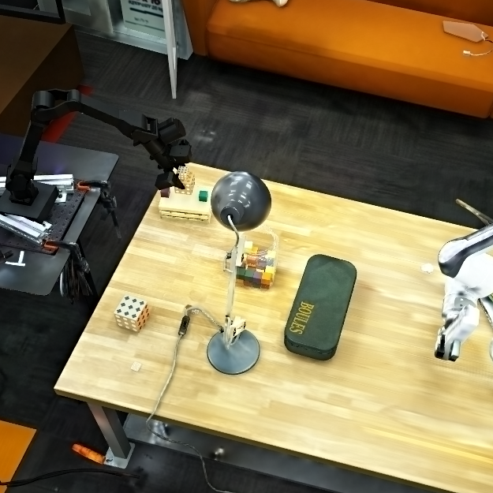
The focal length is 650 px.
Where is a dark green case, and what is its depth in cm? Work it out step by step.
Position in the image: (326, 296)
Edges: (294, 299), (346, 314)
Apparent size = sqrt((346 - 294)^2 + (314 - 299)^2) = 54 px
True size ≈ 15.8 cm
Distance from the camera = focal length * true size / apparent size = 650 * 15.8 / 54 = 190.2 cm
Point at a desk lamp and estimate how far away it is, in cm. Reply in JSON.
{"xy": [237, 202], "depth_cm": 156.1}
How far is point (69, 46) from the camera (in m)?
3.338
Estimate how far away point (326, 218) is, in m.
2.188
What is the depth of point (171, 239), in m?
2.073
